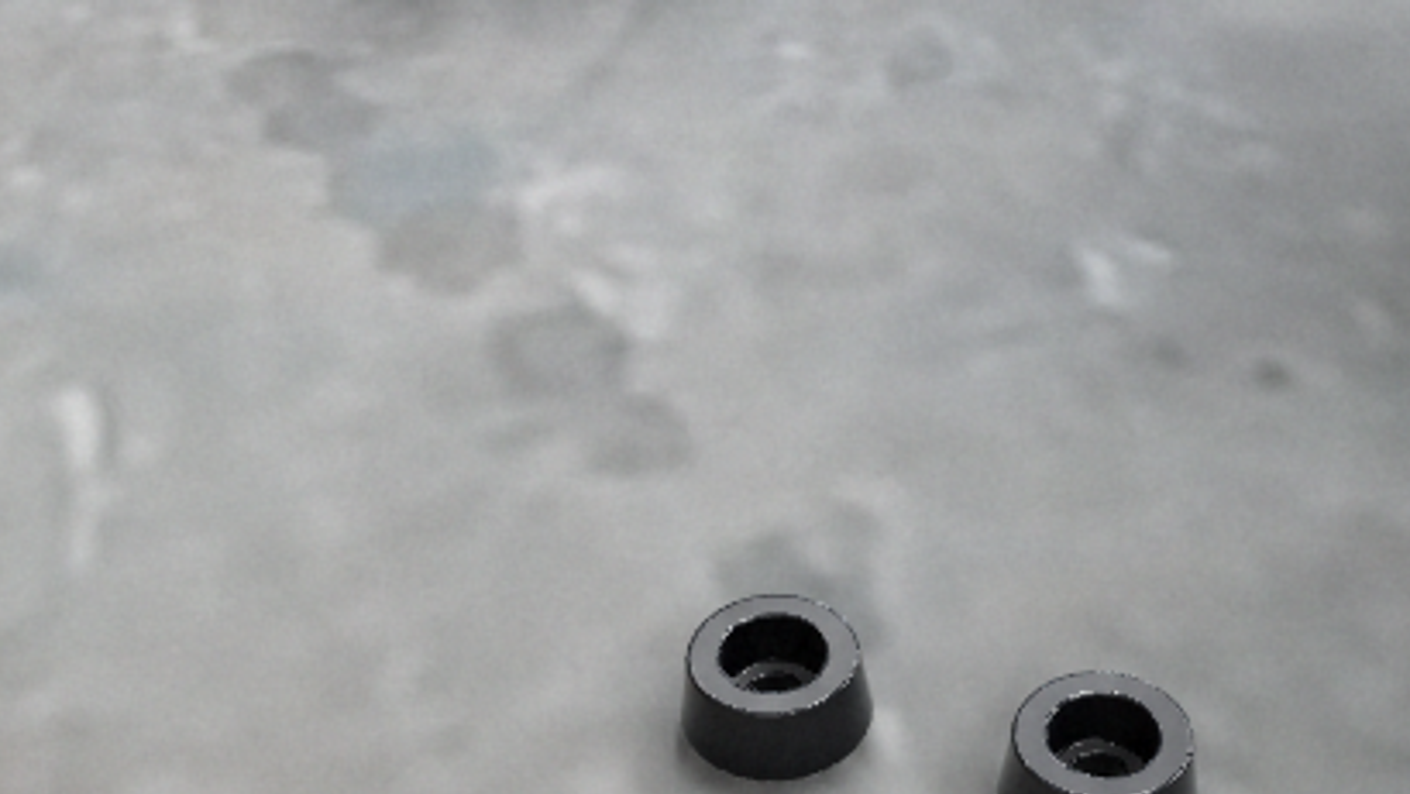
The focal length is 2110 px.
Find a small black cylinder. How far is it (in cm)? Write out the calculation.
Pixel: (816, 696)
Opposite edges: (681, 687), (869, 687)
Size in pixels = 869 − 681 = 188 px
Actual size ≈ 1.5 cm
Depth = focal length × actual size / size in pixels = 2110 × 1.5 / 188 = 16.8 cm
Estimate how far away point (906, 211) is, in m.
0.23
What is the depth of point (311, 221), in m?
0.23
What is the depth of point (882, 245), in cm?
22.0
